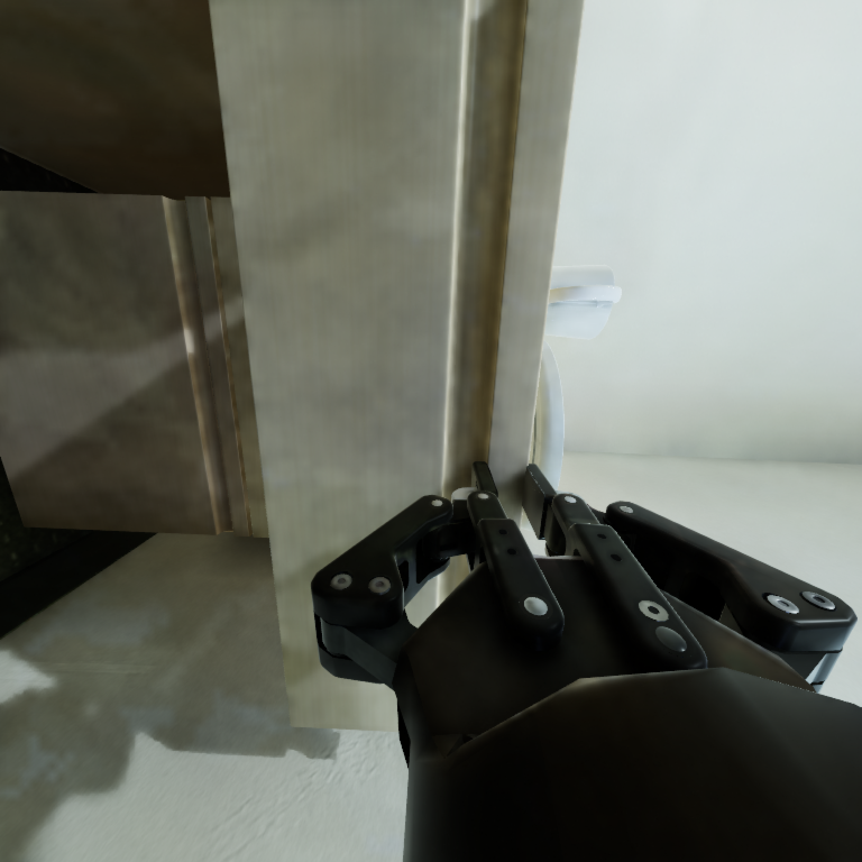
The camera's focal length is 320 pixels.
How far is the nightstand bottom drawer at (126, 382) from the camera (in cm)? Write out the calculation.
Actual size ≈ 38.8 cm
Edge pixels: (126, 194), (126, 530)
Size in the image = 530 - 194 = 336 px
Distance = focal length * actual size / size in the image = 320 * 38.8 / 336 = 37.0 cm
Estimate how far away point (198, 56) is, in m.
0.256
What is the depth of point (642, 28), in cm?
85.0
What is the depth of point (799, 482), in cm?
96.5
